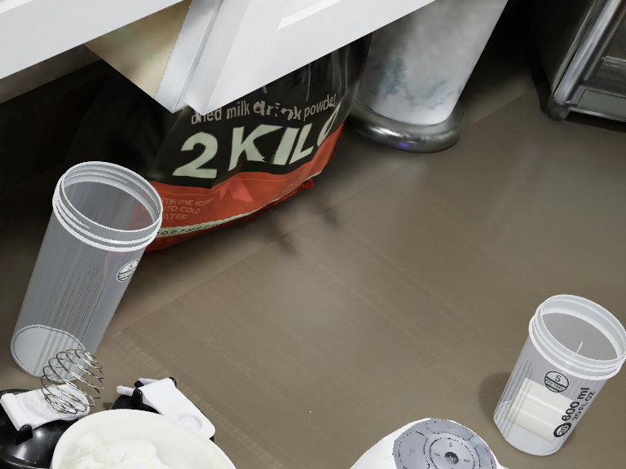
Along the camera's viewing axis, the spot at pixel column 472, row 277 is 237 centimetres out.
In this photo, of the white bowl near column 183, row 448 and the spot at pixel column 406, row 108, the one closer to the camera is the white bowl near column 183, row 448.
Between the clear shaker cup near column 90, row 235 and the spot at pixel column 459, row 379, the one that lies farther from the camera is the spot at pixel column 459, row 379.
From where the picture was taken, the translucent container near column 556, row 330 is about 219 centimetres away.
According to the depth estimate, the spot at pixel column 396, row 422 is 215 centimetres from the camera.
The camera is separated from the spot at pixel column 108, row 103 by 216 centimetres.
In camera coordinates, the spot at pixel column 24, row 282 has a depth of 212 centimetres.
